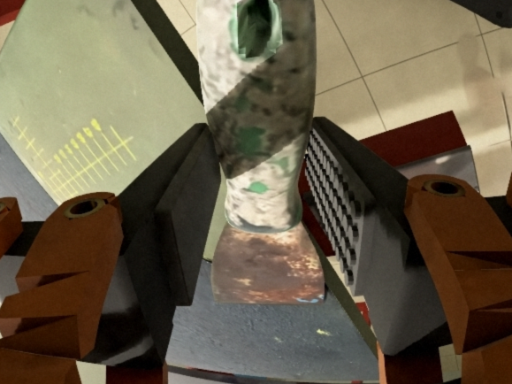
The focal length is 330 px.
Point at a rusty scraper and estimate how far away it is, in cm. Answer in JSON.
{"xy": [250, 108], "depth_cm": 8.4}
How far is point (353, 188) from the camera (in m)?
0.056
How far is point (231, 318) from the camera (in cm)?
26.1
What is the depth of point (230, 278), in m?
0.180
